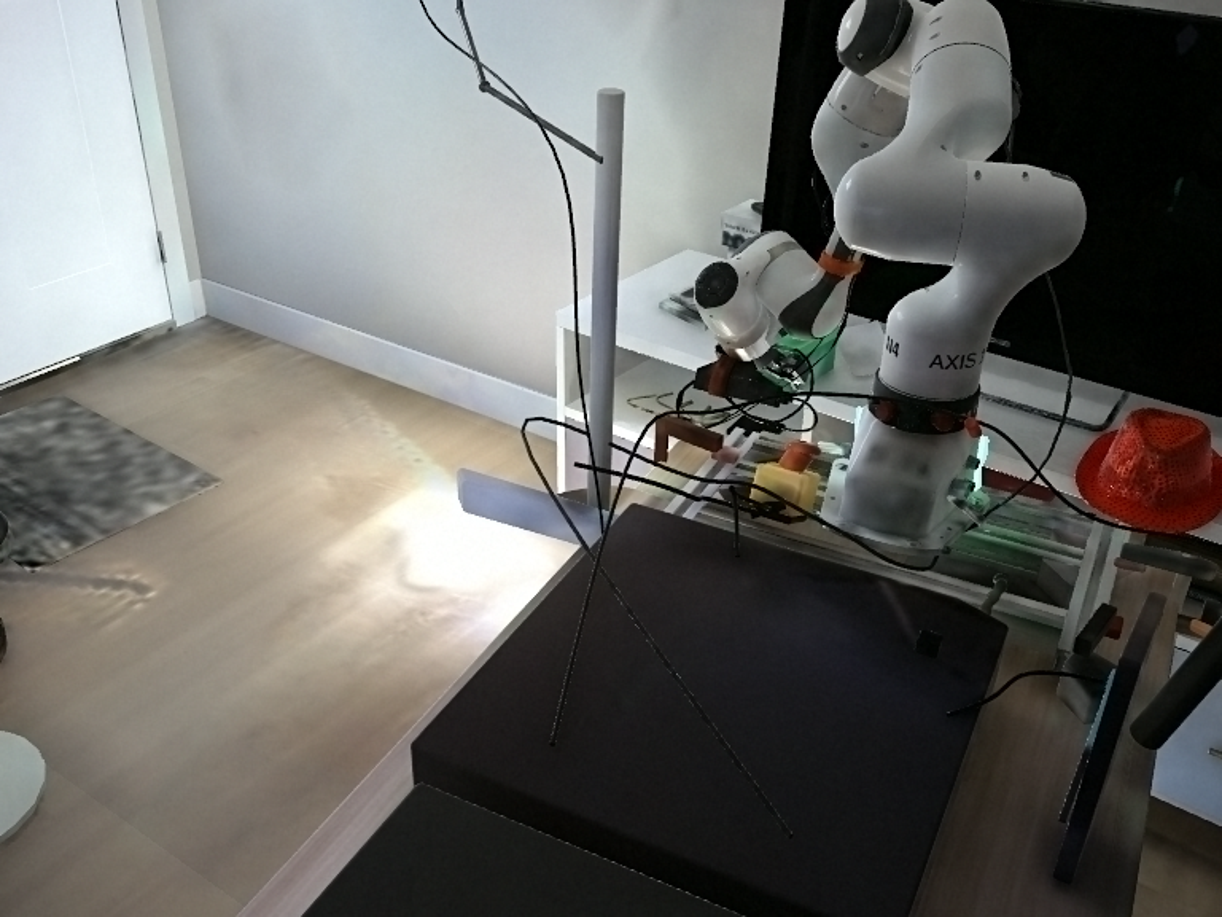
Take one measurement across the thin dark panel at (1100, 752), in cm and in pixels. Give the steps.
Physical size ≈ 25.4 cm
Opposite edges: (1055, 878), (1158, 592)
Size in the image = √((1158 − 1055)² + (878 − 592)²) = 304 px
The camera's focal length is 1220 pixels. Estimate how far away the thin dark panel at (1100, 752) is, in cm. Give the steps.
Depth = focal length × physical size / size in the image = 1220 × 25.4 / 304 = 101.9 cm
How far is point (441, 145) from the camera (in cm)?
298.6
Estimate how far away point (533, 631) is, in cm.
118.4
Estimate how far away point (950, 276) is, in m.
1.338
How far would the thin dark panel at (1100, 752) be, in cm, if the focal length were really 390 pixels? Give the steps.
Depth = focal length × physical size / size in the image = 390 × 25.4 / 304 = 32.6 cm
